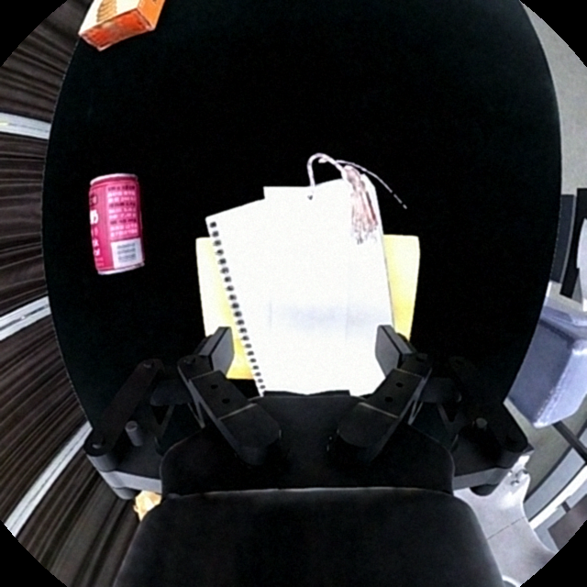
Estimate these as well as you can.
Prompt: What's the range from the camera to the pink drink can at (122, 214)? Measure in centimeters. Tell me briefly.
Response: The depth is 18 cm.

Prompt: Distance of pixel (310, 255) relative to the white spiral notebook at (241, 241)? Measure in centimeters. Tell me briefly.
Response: Looks like 6 cm.

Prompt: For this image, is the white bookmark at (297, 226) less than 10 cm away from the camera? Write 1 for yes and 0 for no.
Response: 0

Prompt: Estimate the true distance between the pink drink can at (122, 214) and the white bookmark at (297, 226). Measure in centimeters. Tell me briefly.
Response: About 15 cm.

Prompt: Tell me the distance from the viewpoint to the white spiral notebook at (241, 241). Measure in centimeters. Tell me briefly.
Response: About 21 cm.

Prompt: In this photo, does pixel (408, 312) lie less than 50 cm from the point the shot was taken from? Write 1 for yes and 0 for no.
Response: 1

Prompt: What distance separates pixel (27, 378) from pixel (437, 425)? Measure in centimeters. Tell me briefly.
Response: About 93 cm apart.

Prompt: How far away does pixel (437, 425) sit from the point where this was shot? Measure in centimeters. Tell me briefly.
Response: Approximately 29 cm.

